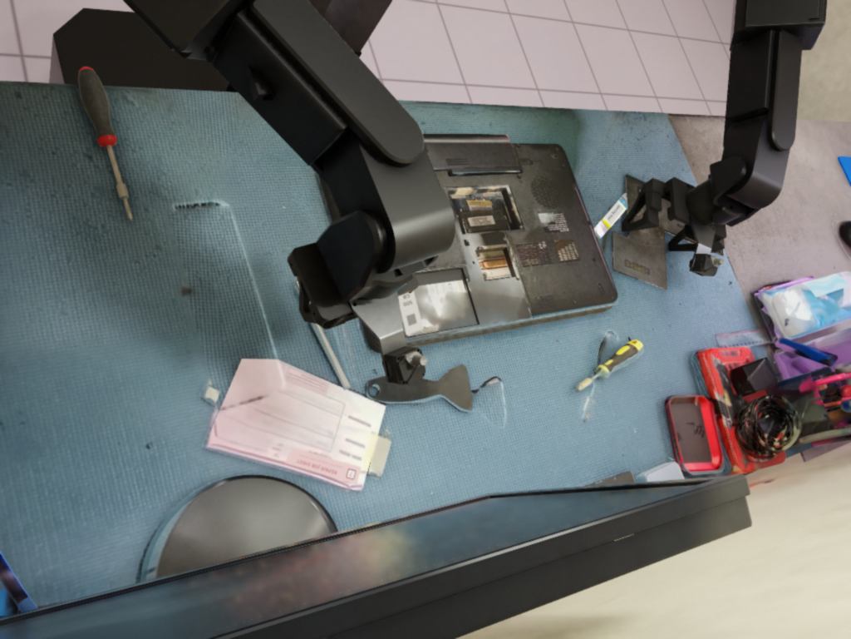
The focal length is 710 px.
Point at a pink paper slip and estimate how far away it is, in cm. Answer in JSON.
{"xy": [294, 428], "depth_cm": 70.5}
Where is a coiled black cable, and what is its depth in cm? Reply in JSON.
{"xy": [761, 419], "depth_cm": 99.8}
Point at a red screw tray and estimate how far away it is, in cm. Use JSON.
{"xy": [683, 413], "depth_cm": 98.4}
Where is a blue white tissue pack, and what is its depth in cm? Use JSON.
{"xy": [813, 305], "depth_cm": 109.4}
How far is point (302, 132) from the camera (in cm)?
51.5
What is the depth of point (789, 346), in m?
1.077
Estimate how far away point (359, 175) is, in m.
0.508
